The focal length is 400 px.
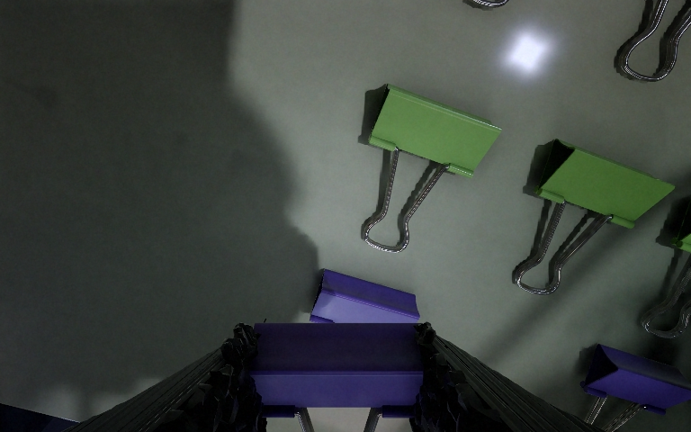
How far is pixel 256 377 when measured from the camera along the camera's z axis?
0.067 m

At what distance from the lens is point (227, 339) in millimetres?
60

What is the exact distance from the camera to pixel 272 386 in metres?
0.070

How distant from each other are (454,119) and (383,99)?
0.070 ft

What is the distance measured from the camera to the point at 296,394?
73 mm

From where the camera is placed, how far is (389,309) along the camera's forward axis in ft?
0.410

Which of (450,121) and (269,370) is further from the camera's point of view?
(450,121)

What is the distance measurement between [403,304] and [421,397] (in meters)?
0.062

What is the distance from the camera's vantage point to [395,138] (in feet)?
0.374

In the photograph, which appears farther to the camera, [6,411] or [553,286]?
[6,411]

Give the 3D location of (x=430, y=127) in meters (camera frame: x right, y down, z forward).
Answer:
(0.023, -0.024, 0.110)

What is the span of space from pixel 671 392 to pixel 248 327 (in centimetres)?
15.1

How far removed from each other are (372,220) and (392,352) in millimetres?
60

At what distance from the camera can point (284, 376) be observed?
67 millimetres

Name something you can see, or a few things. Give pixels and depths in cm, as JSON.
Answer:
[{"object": "green clip", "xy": [473, 135], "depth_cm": 11.0}, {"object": "purple binder clip", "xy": [284, 362], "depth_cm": 6.8}]

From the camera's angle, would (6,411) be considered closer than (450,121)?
No

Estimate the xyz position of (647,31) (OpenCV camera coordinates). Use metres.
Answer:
(0.082, -0.050, 0.109)

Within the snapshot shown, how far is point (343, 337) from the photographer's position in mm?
74
